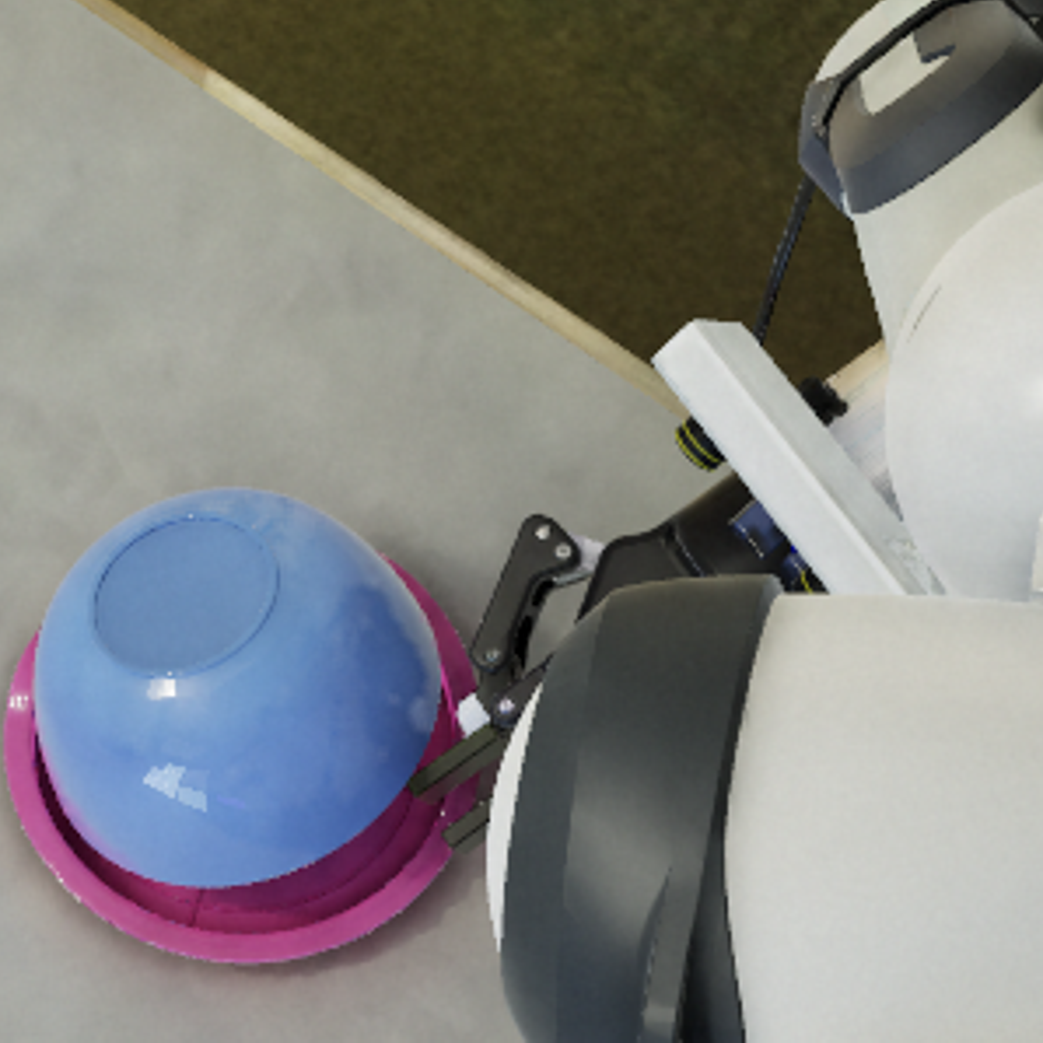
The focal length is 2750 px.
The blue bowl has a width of 6 inches.
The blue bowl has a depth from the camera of 36 inches.
